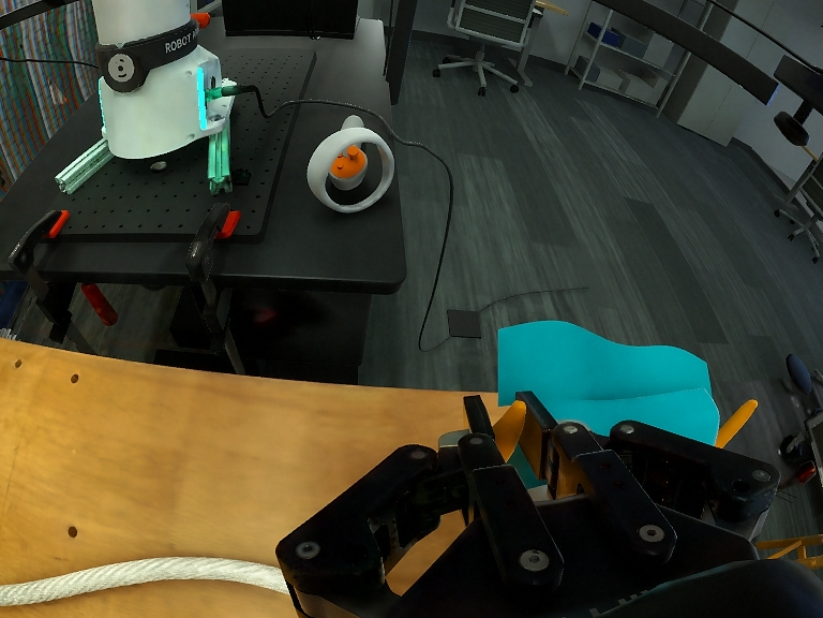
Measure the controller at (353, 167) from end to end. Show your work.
Physical size: about 9.2 cm
Endpoints: (320, 201), (382, 139)
Apparent size = sqrt((382 - 320)^2 + (201 - 139)^2) = 88 px
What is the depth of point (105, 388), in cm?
26.6
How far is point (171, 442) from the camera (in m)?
0.256
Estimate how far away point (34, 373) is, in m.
0.252
